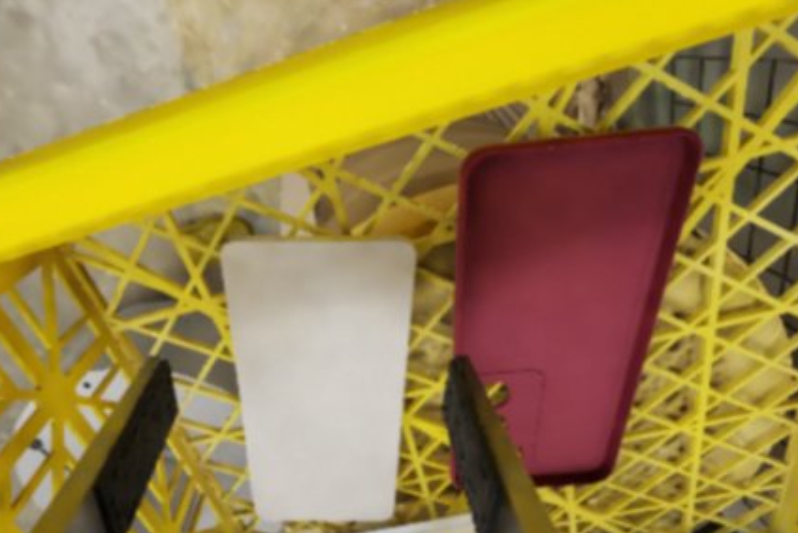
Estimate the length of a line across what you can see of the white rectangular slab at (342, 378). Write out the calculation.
Actual size ≈ 7.2 cm
Edges: (237, 378), (404, 378)
Apparent size = 404 - 237 = 167 px
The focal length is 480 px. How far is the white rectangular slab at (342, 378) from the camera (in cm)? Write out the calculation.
Depth = focal length * actual size / apparent size = 480 * 7.2 / 167 = 20.7 cm
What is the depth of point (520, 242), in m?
0.18
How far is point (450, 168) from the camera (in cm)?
26.0
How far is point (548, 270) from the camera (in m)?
0.19
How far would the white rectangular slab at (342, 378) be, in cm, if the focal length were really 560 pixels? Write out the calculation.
Depth = focal length * actual size / apparent size = 560 * 7.2 / 167 = 24.1 cm
